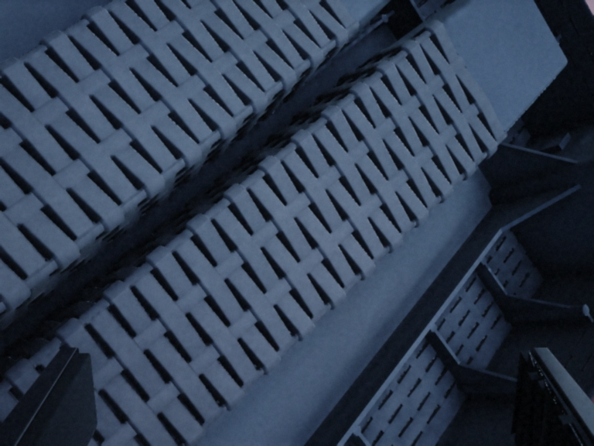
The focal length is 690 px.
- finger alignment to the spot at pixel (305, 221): Right: 2 millimetres / up: 7 millimetres
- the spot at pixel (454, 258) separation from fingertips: 246 millimetres
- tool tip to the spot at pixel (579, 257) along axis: 236 millimetres
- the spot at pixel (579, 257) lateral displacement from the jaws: Right: 162 millimetres
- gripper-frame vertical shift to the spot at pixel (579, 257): Down: 58 millimetres
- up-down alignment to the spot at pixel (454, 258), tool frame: Down: 54 millimetres
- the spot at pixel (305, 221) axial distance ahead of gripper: 102 millimetres
